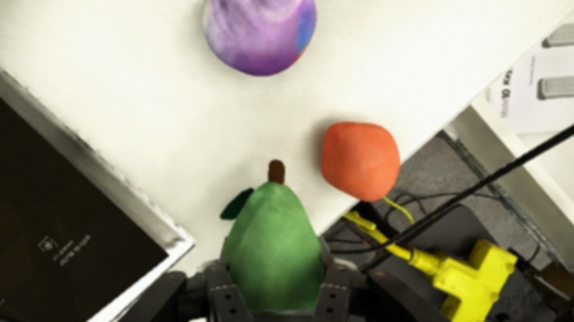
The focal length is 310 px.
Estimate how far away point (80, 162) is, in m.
0.23
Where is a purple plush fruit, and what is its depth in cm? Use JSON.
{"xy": [269, 26], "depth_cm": 15.4}
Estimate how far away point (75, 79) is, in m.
0.22
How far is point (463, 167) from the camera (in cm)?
113.5
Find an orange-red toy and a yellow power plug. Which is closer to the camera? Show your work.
Orange-red toy: at (344, 166), depth: about 18.5 cm
Yellow power plug: at (485, 263), depth: about 35.5 cm
Compare the depths: 18.5 < 35.5
Closer to the camera: orange-red toy
